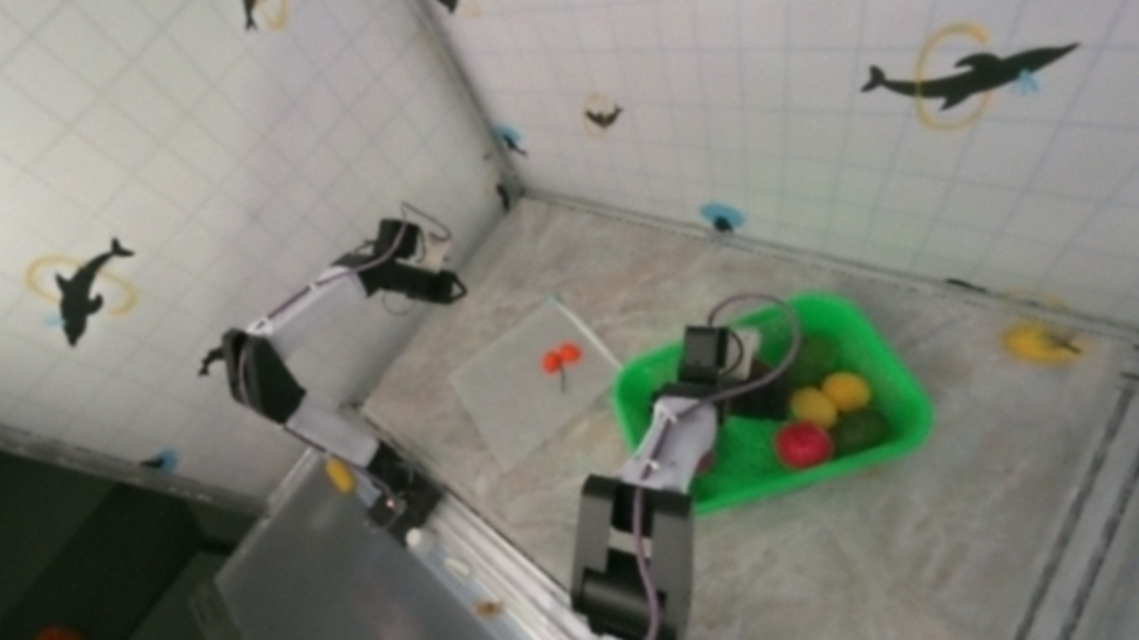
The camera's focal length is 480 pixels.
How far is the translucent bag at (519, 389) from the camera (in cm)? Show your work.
Actual size ≈ 30.9 cm
Endpoints: (475, 425), (593, 331)
Size in the image = √((593 − 475)² + (425 − 331)²) = 151 px
Depth = focal length × actual size / size in the image = 480 × 30.9 / 151 = 98.2 cm
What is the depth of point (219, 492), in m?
1.03
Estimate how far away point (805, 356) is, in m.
0.74
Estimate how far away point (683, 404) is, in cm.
53.9
